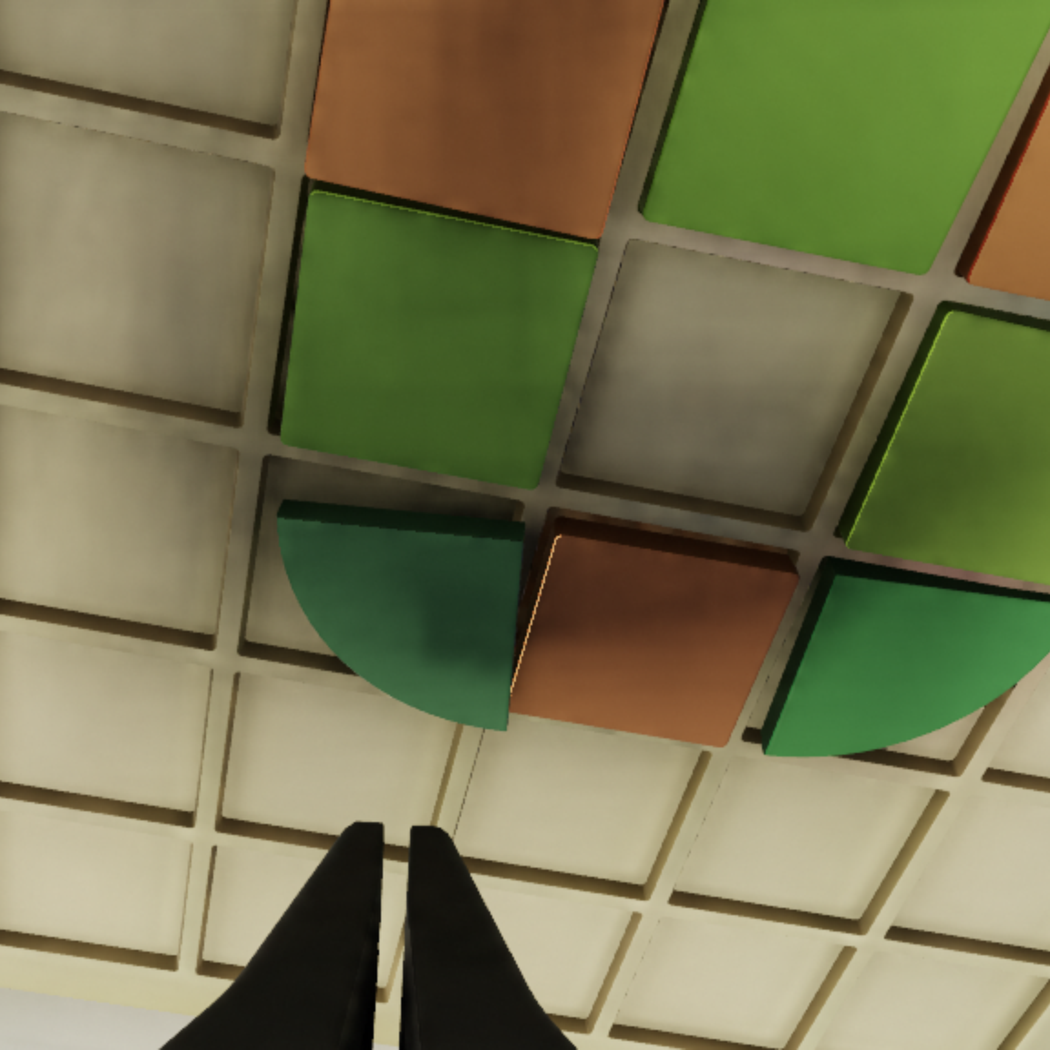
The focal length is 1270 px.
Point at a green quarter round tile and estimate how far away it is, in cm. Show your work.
Location: (411, 626)
Endpoints: (300, 606), (515, 626)
Apparent size = sqrt((515 - 300)**2 + (626 - 606)**2) = 216 px
Physical size ~ 2.3 cm
Depth = focal length * physical size / apparent size = 1270 * 2.3 / 216 = 13.5 cm
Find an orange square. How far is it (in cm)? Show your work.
Location: (582, 662)
Endpoints: (526, 612), (767, 653)
Apparent size = sqrt((767 - 526)**2 + (653 - 612)**2) = 244 px
Physical size ~ 2.6 cm
Depth = focal length * physical size / apparent size = 1270 * 2.6 / 244 = 13.5 cm
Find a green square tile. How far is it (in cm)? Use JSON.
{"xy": [1049, 434], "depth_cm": 12.0}
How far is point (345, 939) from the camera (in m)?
0.09
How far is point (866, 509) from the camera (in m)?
0.13
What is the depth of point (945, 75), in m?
0.10
